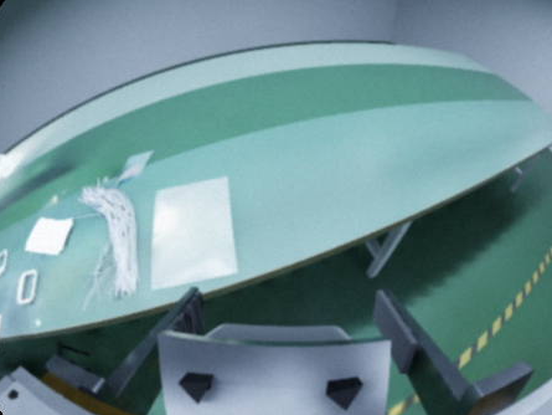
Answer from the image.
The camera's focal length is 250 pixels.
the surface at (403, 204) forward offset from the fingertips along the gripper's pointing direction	0.377 m
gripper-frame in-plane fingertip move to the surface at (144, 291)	left: 0.270 m; down: 0.136 m
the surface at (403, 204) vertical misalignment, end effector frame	up: 0.002 m
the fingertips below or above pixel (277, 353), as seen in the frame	above
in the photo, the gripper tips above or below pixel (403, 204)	below
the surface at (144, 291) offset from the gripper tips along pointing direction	0.228 m
